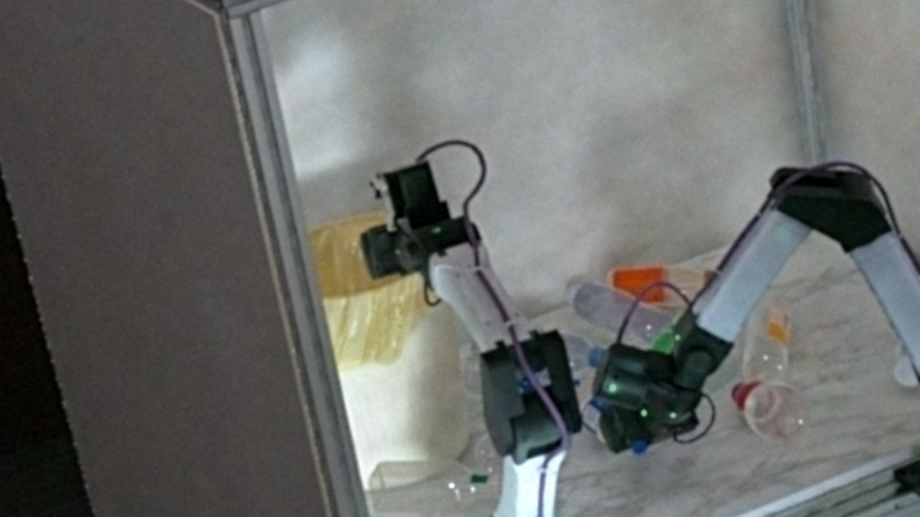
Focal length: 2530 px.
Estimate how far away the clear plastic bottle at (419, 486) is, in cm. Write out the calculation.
Actual span ≈ 17.0 cm
Edges: (369, 486), (497, 486)
Apparent span = 497 − 369 = 128 px
Depth = focal length × actual span ÷ apparent span = 2530 × 17.0 ÷ 128 = 336.0 cm
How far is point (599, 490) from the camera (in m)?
3.302
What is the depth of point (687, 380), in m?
3.102
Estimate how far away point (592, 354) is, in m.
3.560
